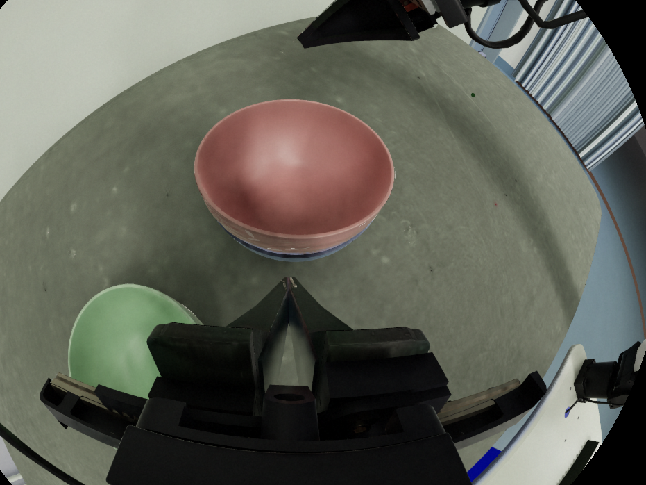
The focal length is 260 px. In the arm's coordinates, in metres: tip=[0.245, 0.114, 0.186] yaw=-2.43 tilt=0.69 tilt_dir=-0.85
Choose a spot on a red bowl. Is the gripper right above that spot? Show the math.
Red bowl: pixel (324, 197)
Spot straight below the gripper: (288, 301)
Gap right in the image ~ 0.032 m
Gap up in the image ~ 0.095 m
Image right, in the arm's axes = (cos(yaw), sin(yaw)) = (cos(-2.43), sin(-2.43)) = (-0.757, -0.653)
Image up, in the arm's axes = (-sin(yaw), cos(yaw)) = (0.653, -0.757)
Move = gap right * image right + gap up * image up = 0.032 * (-0.757, -0.653) + 0.095 * (0.653, -0.757) = (0.038, -0.093) m
New position = tip + move = (0.245, 0.114) + (0.038, -0.093) = (0.283, 0.021) m
Length of the move = sqrt(0.038**2 + (-0.093)**2) = 0.100 m
Lined up (within 0.02 m)? 0.100 >= 0.02, so no
